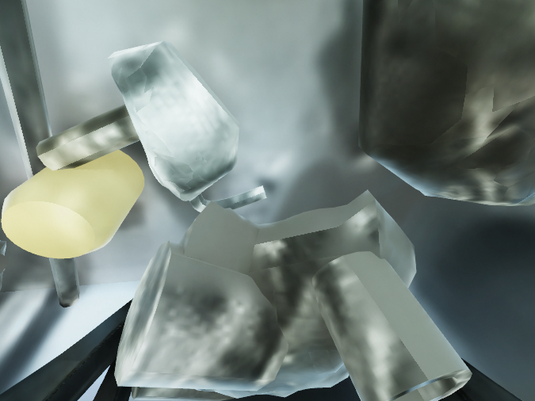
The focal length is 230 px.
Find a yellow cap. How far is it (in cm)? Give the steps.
Location: (74, 217)
Edges: (64, 168), (85, 253)
Apparent size = sqrt((85 - 64)^2 + (253 - 168)^2) = 88 px
Real size ≈ 2.6 cm
Distance = focal length * real size / apparent size = 230 * 2.6 / 88 = 6.8 cm
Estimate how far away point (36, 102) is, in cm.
6.1
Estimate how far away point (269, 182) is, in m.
0.10
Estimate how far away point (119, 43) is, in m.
0.07
